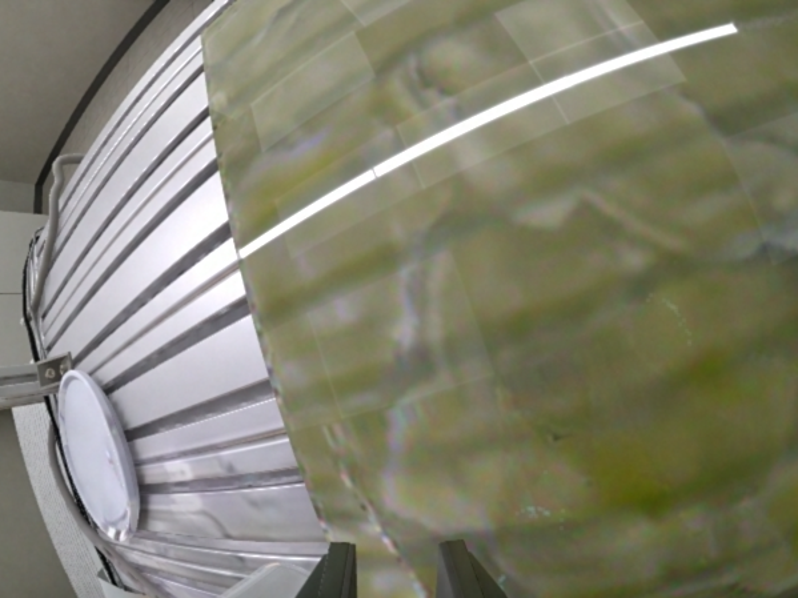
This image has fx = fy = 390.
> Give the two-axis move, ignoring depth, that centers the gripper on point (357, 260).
I'd say 1 centimetre to the left and 9 centimetres up.
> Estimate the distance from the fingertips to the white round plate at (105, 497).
The gap is 31 centimetres.
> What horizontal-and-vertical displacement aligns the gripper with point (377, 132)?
Move 1 centimetre to the left and 14 centimetres up.
